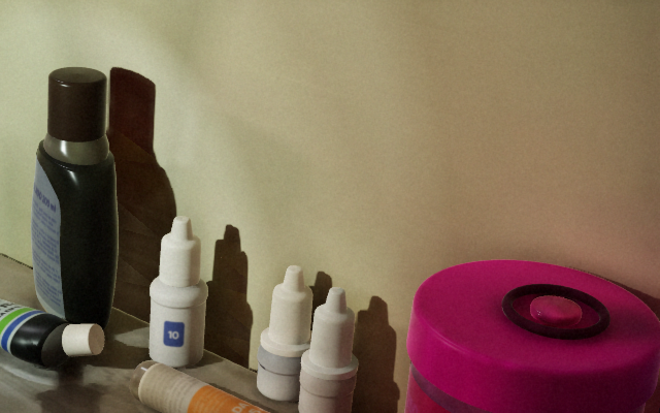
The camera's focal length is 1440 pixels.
closest between the dropper bottle @ [172, 344] and the spot at [542, 98]	spot at [542, 98]
est. distance the spot at [351, 158] to the dropper bottle @ [172, 344] (cm)	12.5
depth to the spot at [221, 177] (cm)	66.7
range to the spot at [484, 265] (cm)	55.8
